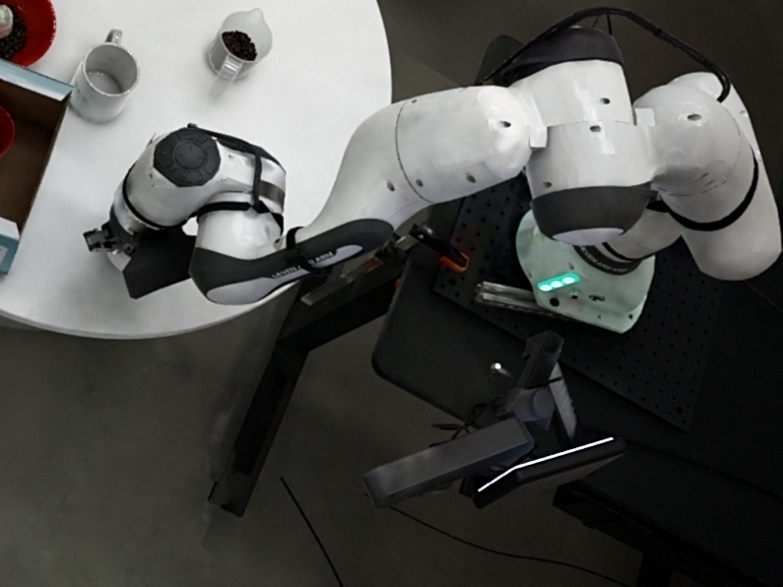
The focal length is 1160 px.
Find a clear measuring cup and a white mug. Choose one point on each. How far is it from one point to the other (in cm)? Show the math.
Clear measuring cup: at (218, 53), depth: about 173.7 cm
White mug: at (104, 94), depth: about 160.3 cm
Offset across the image: about 16.5 cm
Depth offset = 173.7 - 160.3 = 13.4 cm
Distance = sqrt(offset across the image^2 + depth offset^2) = sqrt(16.5^2 + 13.4^2) = 21.3 cm
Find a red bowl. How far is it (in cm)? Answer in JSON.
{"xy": [39, 31], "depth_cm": 167.4}
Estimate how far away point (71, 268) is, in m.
1.613
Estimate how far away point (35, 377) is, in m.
2.277
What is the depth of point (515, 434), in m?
1.178
